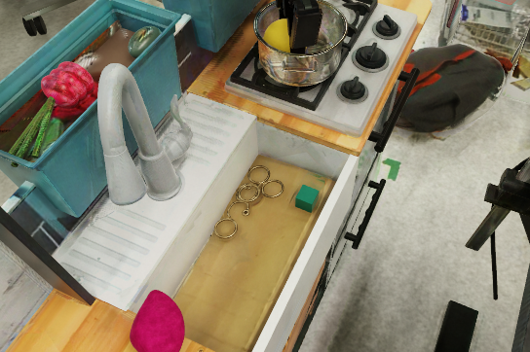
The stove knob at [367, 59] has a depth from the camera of 70.5 centimeters.
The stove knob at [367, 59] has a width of 4.5 centimeters.
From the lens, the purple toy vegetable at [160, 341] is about 45.7 centimeters away.
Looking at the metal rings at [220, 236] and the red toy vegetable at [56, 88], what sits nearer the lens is the red toy vegetable.
